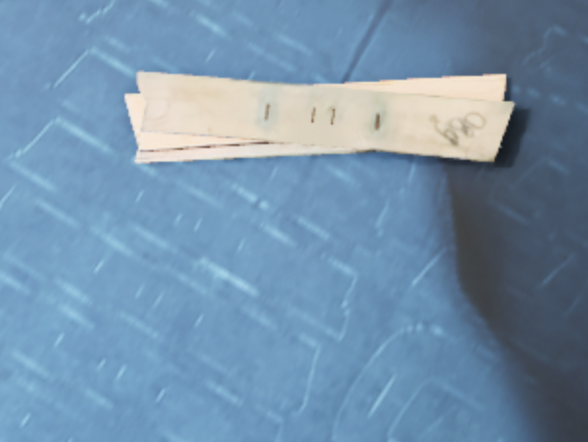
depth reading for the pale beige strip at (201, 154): 71.8 centimeters
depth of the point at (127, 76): 72.9 centimeters
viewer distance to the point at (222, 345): 70.3 centimeters
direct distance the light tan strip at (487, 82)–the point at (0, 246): 26.4 centimeters
